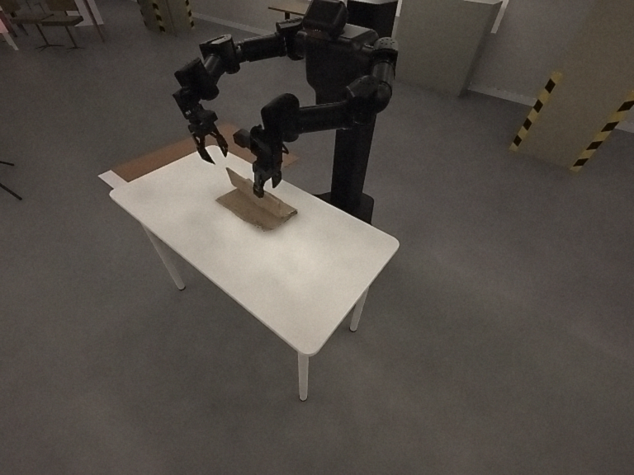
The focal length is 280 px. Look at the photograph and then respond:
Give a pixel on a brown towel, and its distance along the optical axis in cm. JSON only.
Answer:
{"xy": [241, 204], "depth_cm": 125.3}

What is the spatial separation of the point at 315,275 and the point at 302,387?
0.60 meters

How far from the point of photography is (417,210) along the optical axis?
247.0cm

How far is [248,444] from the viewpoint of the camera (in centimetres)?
131.2

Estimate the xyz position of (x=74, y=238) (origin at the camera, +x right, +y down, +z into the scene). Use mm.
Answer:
(-1822, 9, 2127)

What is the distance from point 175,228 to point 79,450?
1.12m

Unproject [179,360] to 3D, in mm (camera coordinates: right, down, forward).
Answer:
(-755, 678, 1554)

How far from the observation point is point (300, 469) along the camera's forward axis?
1256 mm

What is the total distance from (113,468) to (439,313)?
1.84 m

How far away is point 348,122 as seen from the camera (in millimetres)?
841

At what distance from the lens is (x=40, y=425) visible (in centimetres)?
133.6

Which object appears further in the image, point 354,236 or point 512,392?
point 512,392

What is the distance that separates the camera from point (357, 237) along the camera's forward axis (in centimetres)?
115.5

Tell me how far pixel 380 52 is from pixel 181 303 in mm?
1715

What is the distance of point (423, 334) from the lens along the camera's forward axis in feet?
5.58

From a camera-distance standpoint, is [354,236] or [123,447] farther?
[123,447]

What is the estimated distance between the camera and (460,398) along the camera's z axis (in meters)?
1.47
